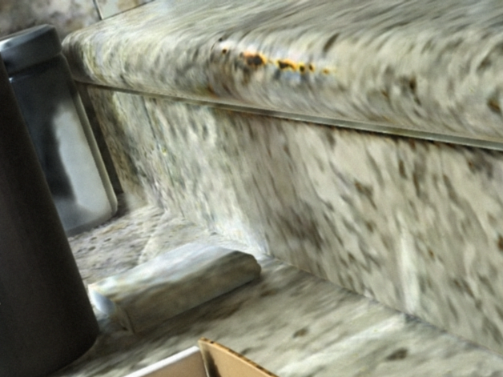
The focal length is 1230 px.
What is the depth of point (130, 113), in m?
0.76
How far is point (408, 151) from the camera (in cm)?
42.6
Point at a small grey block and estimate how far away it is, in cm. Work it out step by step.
Position in the image: (136, 291)
Edges: (103, 312), (247, 253)
Apparent size = √((247 − 103)² + (312 − 253)²) = 156 px
Real size ≈ 7.7 cm
Distance from the camera = focal length × real size ÷ apparent size = 1230 × 7.7 ÷ 156 = 60.7 cm
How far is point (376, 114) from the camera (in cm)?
41.5
